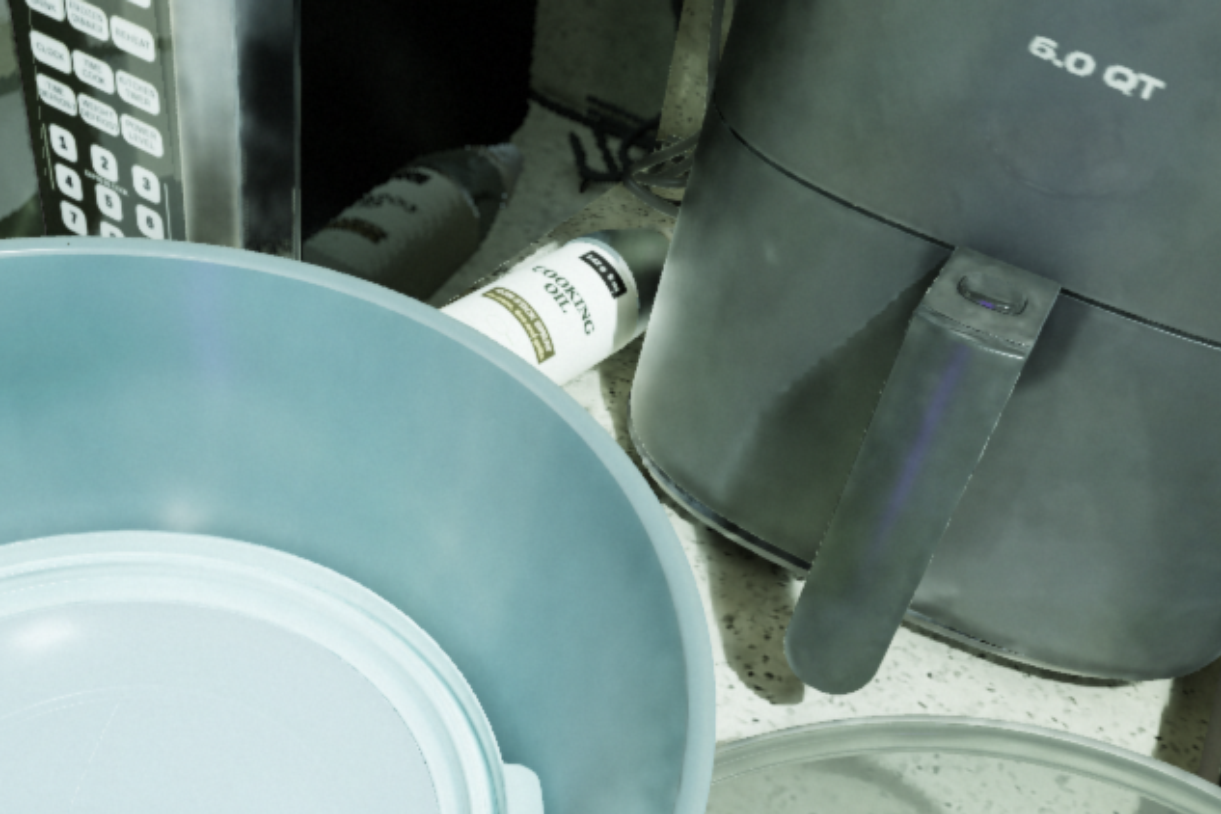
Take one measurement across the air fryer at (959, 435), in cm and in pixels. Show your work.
Physical size ≈ 14.3 cm
Opposite edges: (844, 694), (1031, 274)
Apparent size = √((1031 − 844)² + (694 − 274)²) = 460 px
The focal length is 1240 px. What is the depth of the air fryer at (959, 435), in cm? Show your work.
Distance from the camera = focal length × physical size / apparent size = 1240 × 14.3 / 460 = 38.5 cm
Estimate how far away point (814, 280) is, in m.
0.413
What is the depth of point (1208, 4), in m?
0.318
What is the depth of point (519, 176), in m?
0.555
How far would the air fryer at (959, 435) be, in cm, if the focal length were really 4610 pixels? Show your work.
Distance from the camera = focal length × physical size / apparent size = 4610 × 14.3 / 460 = 143.3 cm
